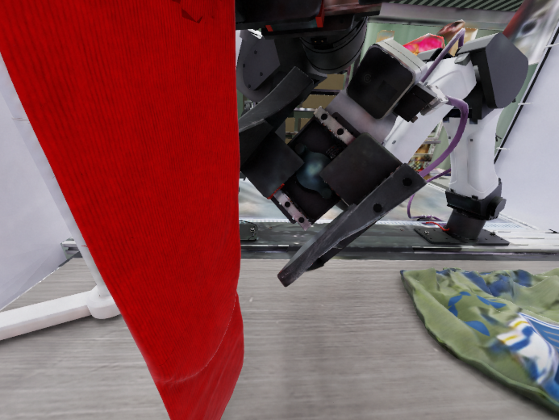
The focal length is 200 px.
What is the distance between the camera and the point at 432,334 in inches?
10.88

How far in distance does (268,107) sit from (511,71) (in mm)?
352

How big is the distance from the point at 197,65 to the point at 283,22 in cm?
6.7

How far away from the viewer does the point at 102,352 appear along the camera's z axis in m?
0.238

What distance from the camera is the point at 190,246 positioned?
79 millimetres

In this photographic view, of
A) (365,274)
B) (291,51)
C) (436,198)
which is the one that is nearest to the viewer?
(291,51)

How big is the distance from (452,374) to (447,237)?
0.353 metres

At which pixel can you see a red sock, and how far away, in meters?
(89, 64), 0.035 meters

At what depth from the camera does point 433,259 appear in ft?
1.486

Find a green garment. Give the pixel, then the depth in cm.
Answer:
(547, 351), 21.6 cm

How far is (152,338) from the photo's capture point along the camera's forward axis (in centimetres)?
6.7

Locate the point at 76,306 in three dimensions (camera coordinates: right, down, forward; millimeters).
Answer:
(-276, 127, 263)

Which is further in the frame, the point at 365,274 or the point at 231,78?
the point at 365,274

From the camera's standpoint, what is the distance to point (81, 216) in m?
0.042

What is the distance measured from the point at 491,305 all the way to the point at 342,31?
1.221 ft

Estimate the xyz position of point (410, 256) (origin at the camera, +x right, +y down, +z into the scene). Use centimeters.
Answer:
(29.3, 10.0, 45.9)

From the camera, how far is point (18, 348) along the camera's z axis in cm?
23.5

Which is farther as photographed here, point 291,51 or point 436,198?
point 436,198

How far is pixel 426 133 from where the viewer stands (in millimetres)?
281
